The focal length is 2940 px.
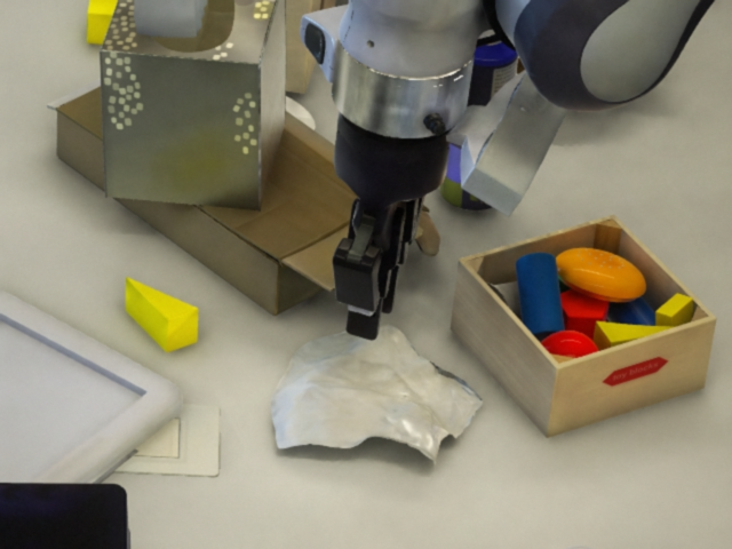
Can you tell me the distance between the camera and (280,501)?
192.9cm

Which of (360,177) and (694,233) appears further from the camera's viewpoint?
(694,233)

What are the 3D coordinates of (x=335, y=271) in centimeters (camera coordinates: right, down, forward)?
(-2.0, -0.2, 191.3)

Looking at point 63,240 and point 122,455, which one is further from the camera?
point 63,240

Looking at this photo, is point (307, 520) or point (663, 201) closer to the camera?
point (307, 520)

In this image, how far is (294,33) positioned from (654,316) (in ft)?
1.296

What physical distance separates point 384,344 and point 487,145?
0.249 meters

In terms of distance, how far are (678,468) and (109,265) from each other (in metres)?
0.438

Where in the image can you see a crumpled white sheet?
[399,396]

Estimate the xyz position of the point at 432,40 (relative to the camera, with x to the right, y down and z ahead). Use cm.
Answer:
(4.2, -14.5, 182.9)

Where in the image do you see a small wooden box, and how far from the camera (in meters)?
[515,349], 2.009 meters

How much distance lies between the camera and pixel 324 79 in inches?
91.73

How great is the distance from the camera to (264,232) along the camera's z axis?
81.70 inches

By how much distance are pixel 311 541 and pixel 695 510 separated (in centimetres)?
26.0

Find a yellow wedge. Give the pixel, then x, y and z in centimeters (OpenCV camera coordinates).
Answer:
(170, 325), at (-13.4, 3.5, 202.8)

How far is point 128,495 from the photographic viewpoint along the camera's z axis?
1.922 meters

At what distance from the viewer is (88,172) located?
2.191 m

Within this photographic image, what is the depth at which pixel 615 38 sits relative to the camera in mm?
1764

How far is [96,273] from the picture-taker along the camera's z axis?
6.915 ft

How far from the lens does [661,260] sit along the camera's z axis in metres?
2.173

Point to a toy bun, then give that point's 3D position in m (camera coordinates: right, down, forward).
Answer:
[597,280], at (0.161, 0.004, 2.044)
